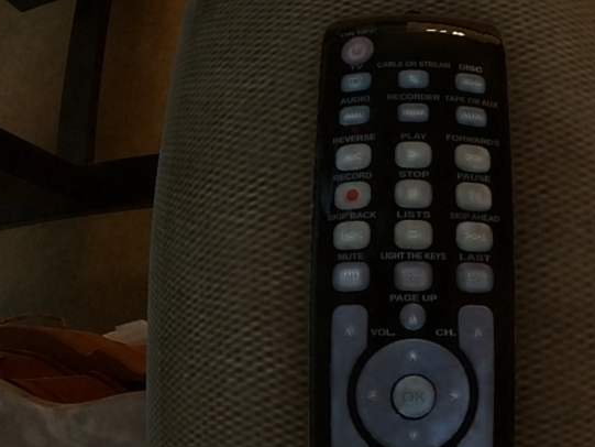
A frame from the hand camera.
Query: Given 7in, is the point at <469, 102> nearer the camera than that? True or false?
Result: true
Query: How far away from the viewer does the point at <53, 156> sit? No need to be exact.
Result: Close to 30in.
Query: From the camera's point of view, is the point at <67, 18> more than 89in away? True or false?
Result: false
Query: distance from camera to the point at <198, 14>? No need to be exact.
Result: The depth is 9in.
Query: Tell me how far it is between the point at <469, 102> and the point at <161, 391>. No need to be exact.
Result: It's about 6in.
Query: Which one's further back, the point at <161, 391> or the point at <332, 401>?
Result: The point at <161, 391> is the more distant one.
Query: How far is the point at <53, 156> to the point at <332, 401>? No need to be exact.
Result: About 29in apart.
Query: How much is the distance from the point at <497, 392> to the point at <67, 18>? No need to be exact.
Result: About 47in.
